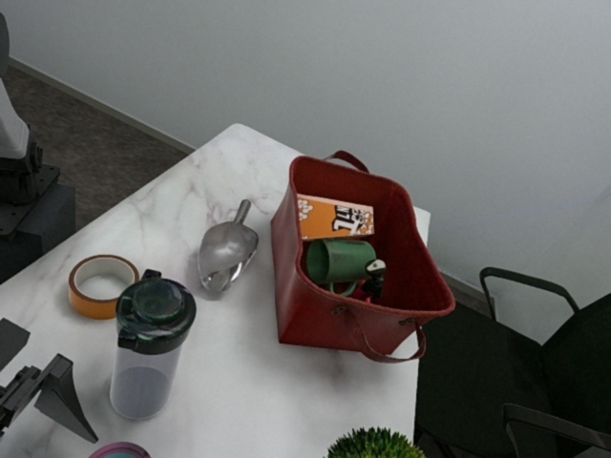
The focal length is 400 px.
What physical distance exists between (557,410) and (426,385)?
15.94 inches

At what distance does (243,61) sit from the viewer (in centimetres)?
189.1

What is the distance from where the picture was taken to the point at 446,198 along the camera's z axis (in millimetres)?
1950

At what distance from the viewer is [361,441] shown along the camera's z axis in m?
0.383

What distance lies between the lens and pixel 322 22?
1699mm

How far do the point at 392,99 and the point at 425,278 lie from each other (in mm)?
1269

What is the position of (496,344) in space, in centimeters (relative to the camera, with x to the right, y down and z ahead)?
(61.9, 37.5, 130.5)

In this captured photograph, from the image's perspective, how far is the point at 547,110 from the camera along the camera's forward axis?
162.1 cm

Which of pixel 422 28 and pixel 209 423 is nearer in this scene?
pixel 209 423

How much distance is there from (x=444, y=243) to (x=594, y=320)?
3.116 ft

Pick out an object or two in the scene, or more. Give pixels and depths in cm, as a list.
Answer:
- orange tape roll (112, 267): 65.0 cm
- silver metal scoop (226, 262): 76.8 cm
- clear container (142, 335): 39.5 cm

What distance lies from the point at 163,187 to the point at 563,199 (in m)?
1.715

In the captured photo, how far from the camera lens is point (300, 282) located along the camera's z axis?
1.948ft

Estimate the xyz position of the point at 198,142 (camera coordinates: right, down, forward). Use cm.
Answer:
(-58.8, -47.3, 221.0)

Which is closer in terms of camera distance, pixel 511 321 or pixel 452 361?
pixel 452 361

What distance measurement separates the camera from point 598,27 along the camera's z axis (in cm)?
143.5

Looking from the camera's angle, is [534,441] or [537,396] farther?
[537,396]

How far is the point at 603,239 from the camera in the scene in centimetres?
156.9
